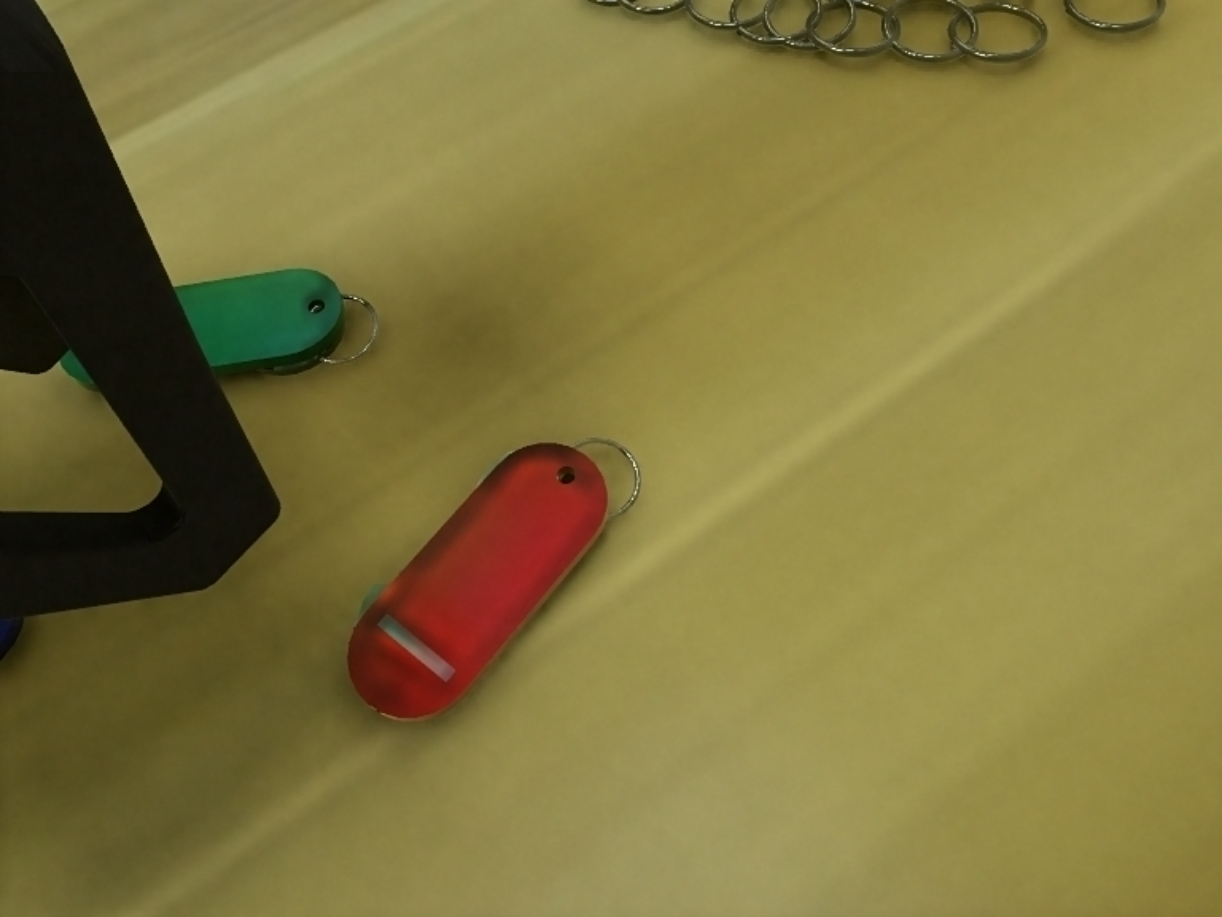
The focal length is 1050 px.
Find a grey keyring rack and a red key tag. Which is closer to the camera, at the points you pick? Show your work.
Grey keyring rack: at (922, 58), depth ≈ 24.1 cm
Red key tag: at (389, 656), depth ≈ 17.8 cm
Compare the depths: 17.8 < 24.1
Answer: red key tag
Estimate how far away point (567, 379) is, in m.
0.21
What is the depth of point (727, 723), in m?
0.17
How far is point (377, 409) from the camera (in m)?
0.21
